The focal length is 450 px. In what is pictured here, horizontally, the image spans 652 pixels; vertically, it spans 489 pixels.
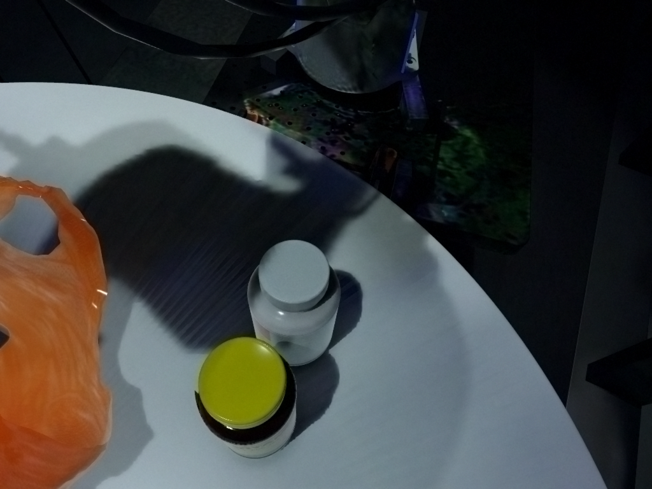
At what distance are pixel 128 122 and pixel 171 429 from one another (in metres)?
0.284

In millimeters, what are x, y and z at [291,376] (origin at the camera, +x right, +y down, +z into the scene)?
(-18, 69, 231)

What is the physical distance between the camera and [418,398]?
310 millimetres

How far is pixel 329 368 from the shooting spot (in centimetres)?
31.6

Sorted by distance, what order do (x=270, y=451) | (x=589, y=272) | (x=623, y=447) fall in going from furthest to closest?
(x=589, y=272), (x=623, y=447), (x=270, y=451)

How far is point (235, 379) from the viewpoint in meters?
0.202

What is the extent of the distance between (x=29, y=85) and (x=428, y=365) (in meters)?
0.455

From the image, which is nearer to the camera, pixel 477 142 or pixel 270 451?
pixel 270 451

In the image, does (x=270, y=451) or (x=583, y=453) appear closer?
(x=270, y=451)

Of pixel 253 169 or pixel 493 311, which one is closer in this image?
pixel 493 311

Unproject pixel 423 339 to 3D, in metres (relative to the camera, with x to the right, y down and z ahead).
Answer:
(0.072, 0.070, 0.332)

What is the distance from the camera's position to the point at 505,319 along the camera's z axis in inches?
13.54

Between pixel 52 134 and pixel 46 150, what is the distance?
0.020 metres

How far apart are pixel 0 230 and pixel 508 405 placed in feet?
1.340

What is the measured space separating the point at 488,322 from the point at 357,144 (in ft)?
0.998

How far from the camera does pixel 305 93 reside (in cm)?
60.1

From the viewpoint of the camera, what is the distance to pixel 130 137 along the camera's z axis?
0.413 metres

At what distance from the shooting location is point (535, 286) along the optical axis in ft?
5.092

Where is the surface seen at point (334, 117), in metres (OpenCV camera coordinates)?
(0.011, -0.167, 0.585)

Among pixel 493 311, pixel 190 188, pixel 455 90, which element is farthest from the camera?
pixel 455 90

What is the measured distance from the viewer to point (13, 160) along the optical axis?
391mm

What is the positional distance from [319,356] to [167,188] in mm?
197

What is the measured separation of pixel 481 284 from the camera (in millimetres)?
1537
